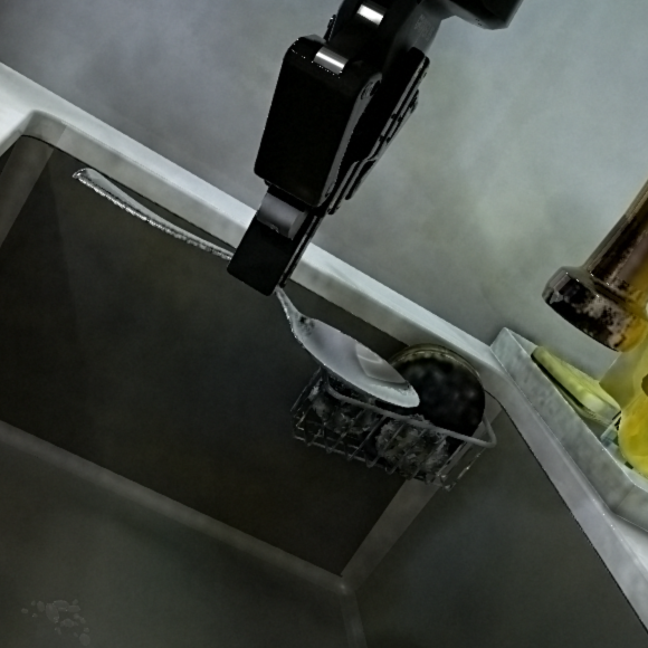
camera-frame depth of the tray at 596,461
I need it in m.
0.61 m
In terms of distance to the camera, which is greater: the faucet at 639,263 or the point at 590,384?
The point at 590,384
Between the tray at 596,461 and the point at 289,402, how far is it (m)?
0.24 m
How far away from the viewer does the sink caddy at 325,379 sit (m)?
0.69 m
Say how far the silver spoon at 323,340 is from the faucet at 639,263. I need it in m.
0.16 m
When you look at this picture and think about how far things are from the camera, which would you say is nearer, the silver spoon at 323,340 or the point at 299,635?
The silver spoon at 323,340
